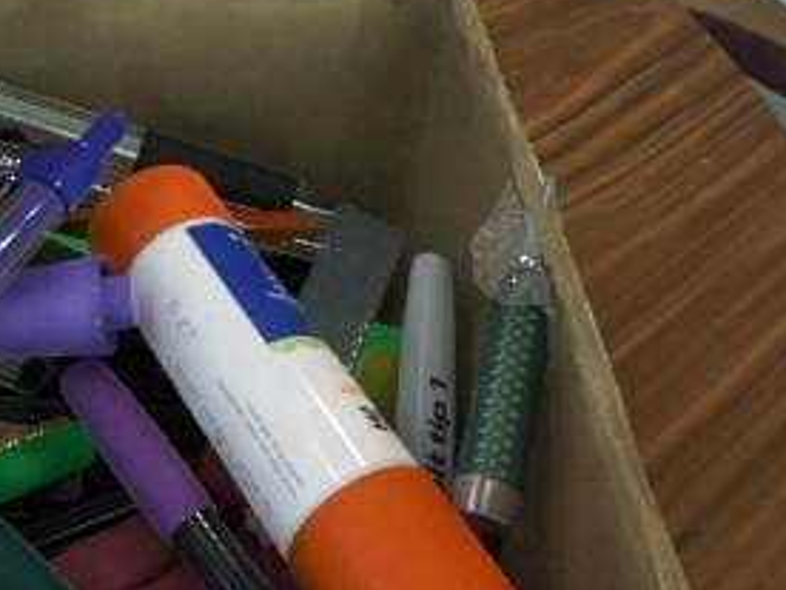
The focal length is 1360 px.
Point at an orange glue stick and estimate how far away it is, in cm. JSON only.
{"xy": [266, 366], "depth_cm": 22.4}
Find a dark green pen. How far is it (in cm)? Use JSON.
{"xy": [12, 571], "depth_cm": 20.4}
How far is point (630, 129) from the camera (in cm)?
44.7
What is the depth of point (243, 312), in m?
0.23
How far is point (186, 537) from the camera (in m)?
0.21
